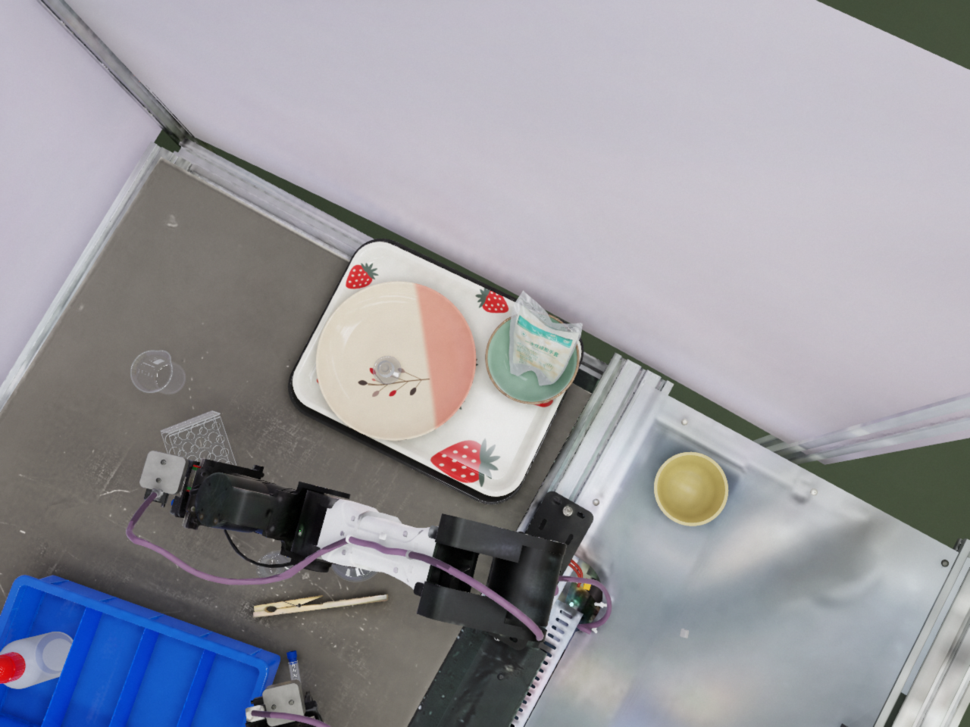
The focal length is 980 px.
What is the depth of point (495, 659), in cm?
127.6
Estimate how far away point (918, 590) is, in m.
1.261
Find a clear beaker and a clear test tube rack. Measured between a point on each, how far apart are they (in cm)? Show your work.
Clear beaker: pixel (170, 380), depth ≈ 129.1 cm
Clear test tube rack: pixel (212, 444), depth ≈ 131.0 cm
Offset in the image plane ≈ 10.0 cm
Depth offset = 131.0 - 129.1 = 1.9 cm
Distance = √(offset in the image plane² + depth offset²) = √(10.0² + 1.9²) = 10.2 cm
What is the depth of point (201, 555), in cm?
132.2
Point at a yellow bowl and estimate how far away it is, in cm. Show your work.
Location: (686, 475)
Opposite edges: (654, 489), (728, 489)
Size in the image = 728 - 654 = 74 px
Physical size ≈ 9.4 cm
Depth = focal length · physical size / size in the image = 980 · 9.4 / 74 = 124.5 cm
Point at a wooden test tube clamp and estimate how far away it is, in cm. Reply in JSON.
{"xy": [260, 613], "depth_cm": 129.4}
